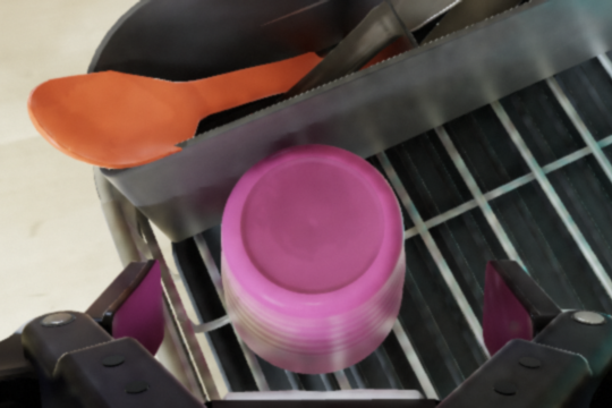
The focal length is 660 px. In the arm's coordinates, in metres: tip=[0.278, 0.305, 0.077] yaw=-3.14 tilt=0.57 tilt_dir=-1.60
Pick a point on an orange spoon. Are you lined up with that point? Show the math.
Orange spoon: pixel (86, 107)
Spot straight below the gripper: (321, 302)
Gap right in the image ≈ -0.065 m
Gap up in the image ≈ 0.047 m
Image right, in the arm's axes = (cos(yaw), sin(yaw)) = (cos(-3.14), sin(-3.14)) = (-1.000, -0.002)
Image up, in the arm's axes = (-sin(yaw), cos(yaw)) = (0.002, -1.000)
Move = gap right × image right + gap up × image up = -0.065 × (-1.000, -0.002) + 0.047 × (0.002, -1.000) = (0.065, -0.047) m
New position = tip + move = (0.278, 0.305) + (0.065, -0.047) = (0.343, 0.258) m
Length of the move = √(0.065² + (-0.047)²) = 0.080 m
Lined up (within 0.02 m)? 0.080 ≥ 0.02, so no
